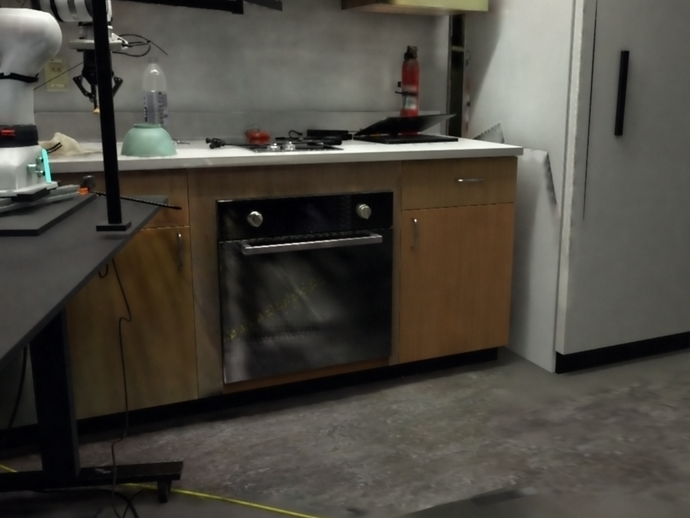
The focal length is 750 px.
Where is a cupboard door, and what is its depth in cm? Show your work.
Pixel: (437, 256)
Endpoints: (455, 353), (458, 206)
Size in the image = √((458 - 455)² + (353 - 206)²) = 147 px
Physical size ≈ 56.6 cm
Distance = focal length · physical size / size in the image = 750 · 56.6 / 147 = 288.8 cm
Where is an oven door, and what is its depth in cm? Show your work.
Pixel: (310, 319)
Endpoints: (221, 312), (392, 298)
Size in the image = √((392 - 221)² + (312 - 298)²) = 172 px
Physical size ≈ 59.7 cm
Distance = focal length · physical size / size in the image = 750 · 59.7 / 172 = 260.3 cm
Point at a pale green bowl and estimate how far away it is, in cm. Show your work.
Pixel: (150, 135)
Endpoints: (124, 140), (172, 140)
Size in the image = 172 - 124 = 48 px
Physical size ≈ 13.9 cm
Distance = focal length · physical size / size in the image = 750 · 13.9 / 48 = 217.2 cm
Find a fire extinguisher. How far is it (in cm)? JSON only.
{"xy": [409, 93], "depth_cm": 307.5}
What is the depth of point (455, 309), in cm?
281.9
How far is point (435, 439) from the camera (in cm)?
238.1
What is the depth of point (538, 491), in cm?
209.0
